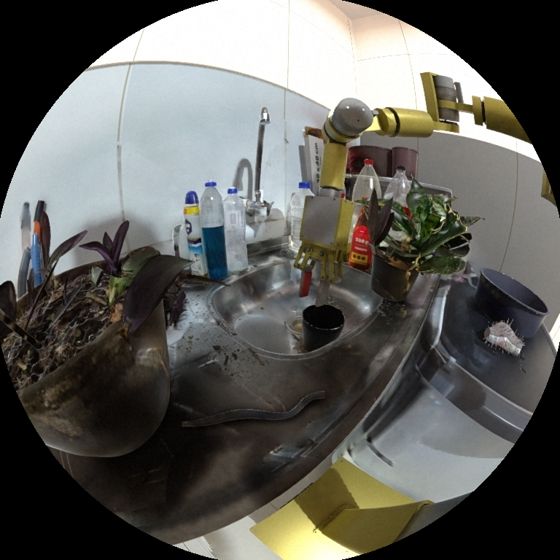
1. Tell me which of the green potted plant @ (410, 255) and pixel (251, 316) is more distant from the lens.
Pixel (251, 316)
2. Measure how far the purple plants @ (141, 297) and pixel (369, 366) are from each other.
Around 292 millimetres
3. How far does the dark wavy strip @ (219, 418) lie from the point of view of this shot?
Around 173 millimetres
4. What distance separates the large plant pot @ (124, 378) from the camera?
Around 92 millimetres
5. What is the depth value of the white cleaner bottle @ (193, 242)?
Around 423 millimetres
